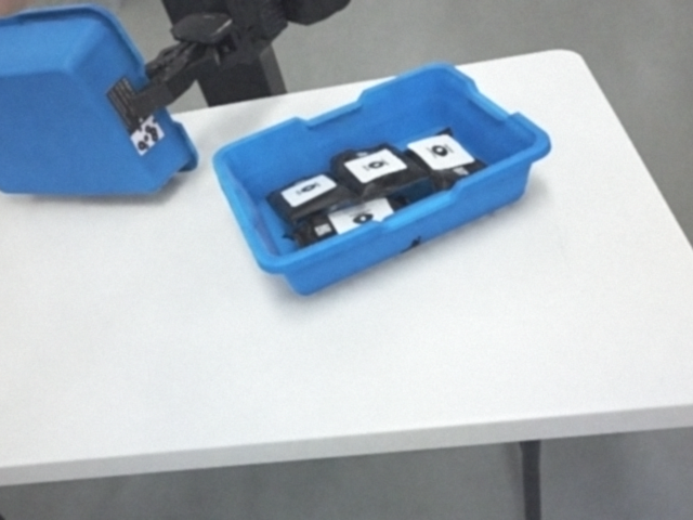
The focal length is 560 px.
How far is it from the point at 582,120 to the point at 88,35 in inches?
22.82

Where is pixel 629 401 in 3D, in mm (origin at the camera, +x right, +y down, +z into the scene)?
(220, 110, 428)

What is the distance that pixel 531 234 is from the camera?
57.4 centimetres

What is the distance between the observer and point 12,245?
766 millimetres

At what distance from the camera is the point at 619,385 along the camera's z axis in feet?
1.44

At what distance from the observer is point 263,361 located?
1.757 ft

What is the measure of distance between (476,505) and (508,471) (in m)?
0.10

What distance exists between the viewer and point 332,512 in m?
1.19

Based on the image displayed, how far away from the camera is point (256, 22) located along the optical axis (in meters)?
0.79

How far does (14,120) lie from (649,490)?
1.23 metres

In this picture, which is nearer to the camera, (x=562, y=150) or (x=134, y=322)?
(x=134, y=322)

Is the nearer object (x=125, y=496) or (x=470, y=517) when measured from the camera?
(x=470, y=517)

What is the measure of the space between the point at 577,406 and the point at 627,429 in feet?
0.17

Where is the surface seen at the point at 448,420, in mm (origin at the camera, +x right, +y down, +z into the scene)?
(83, 130, 451)

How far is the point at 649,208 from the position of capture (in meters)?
0.56

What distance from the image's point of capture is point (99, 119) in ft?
2.11

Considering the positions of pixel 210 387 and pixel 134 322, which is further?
pixel 134 322
